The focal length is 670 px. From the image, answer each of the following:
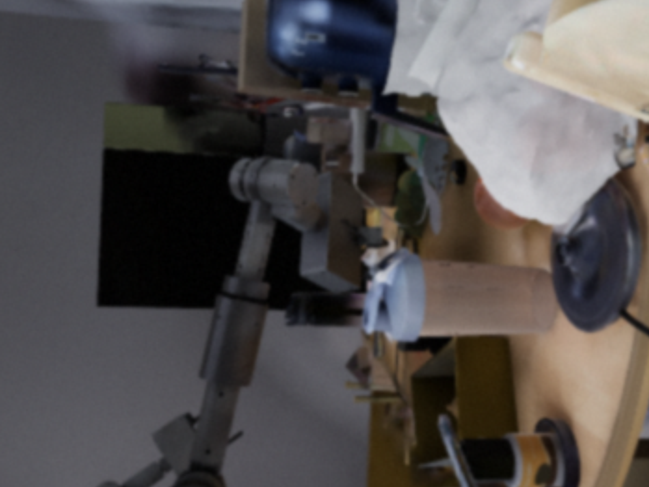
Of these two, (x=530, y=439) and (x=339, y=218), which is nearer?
(x=530, y=439)

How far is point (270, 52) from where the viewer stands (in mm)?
894

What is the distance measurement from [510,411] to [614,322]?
10.11 inches

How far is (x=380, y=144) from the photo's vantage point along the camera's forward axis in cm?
119.9

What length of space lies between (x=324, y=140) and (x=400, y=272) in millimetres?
588

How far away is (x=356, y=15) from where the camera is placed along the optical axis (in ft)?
2.73

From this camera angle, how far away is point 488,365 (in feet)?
2.56

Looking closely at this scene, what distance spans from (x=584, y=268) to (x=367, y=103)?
0.61 meters

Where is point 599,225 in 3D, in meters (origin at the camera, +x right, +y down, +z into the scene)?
(0.238, -0.015, 0.563)

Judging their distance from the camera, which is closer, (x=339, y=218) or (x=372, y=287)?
(x=372, y=287)

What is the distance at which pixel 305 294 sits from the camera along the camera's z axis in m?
1.42

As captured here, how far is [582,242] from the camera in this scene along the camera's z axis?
22.62 inches

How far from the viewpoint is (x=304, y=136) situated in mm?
1388

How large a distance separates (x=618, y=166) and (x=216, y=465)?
0.53 metres

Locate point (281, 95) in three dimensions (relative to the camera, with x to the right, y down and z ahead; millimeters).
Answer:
(-68, -241, 1092)

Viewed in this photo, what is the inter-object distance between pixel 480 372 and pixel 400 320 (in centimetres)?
17.5

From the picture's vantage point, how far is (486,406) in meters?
0.76

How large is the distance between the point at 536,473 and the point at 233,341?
0.34 metres

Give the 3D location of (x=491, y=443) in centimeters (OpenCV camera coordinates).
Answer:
(16.0, 19.0, 63.7)

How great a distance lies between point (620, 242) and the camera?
0.53 meters
